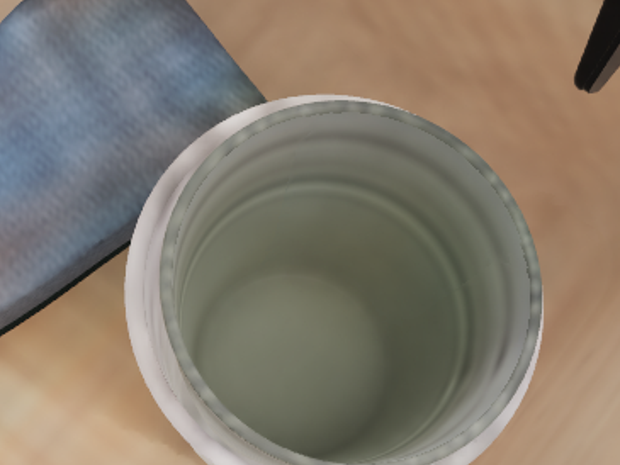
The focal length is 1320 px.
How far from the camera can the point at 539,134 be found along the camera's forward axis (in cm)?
37.8

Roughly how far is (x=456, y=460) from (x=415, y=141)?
67 millimetres

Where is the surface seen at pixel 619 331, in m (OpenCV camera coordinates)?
(0.079, 0.025, 0.334)

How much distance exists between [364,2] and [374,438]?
134 millimetres

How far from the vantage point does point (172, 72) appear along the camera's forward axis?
365 millimetres

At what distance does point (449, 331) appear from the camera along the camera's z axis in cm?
30.6

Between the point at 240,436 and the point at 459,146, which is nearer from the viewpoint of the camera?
the point at 240,436

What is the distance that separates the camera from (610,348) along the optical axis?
12.98 inches

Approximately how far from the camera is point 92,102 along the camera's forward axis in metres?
0.36

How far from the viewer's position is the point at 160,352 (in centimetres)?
29.4

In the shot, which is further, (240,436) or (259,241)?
(259,241)

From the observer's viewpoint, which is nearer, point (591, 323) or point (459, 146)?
point (459, 146)

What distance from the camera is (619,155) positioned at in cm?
36.3

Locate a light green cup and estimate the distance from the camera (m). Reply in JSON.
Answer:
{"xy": [408, 308], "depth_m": 0.326}

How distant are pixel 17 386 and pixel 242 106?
96mm

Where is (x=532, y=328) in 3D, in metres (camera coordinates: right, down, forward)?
(0.045, 0.019, 0.263)

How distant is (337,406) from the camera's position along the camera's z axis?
13.14 inches

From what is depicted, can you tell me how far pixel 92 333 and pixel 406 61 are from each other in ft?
0.40
